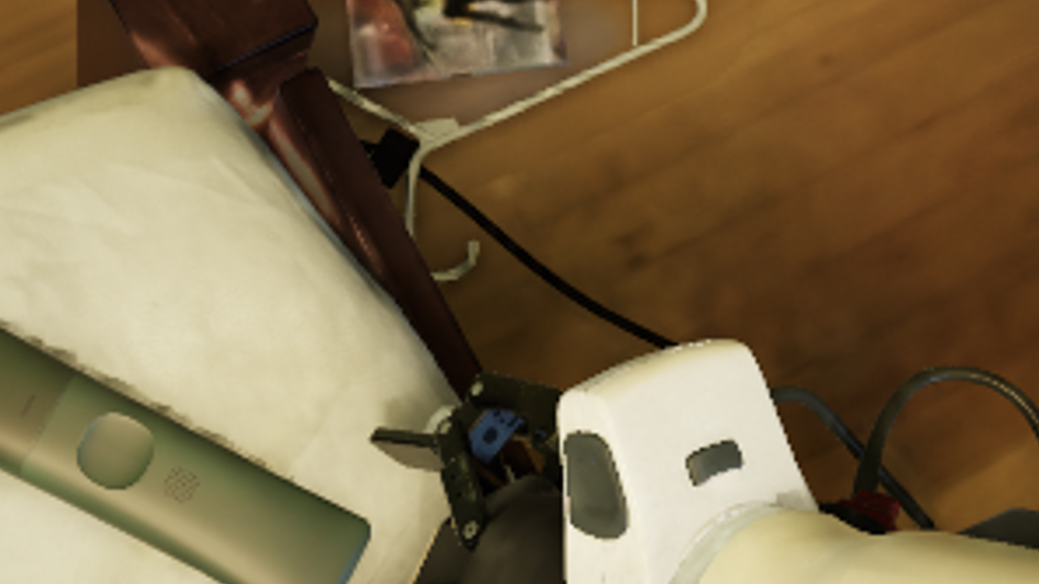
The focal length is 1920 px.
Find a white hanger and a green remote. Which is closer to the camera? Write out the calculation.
White hanger: at (439, 138), depth ≈ 146.4 cm
Green remote: at (75, 417), depth ≈ 73.6 cm
Depths: 73.6 < 146.4
Answer: green remote
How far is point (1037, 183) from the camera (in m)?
1.534
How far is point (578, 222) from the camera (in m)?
1.477
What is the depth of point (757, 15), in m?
1.536
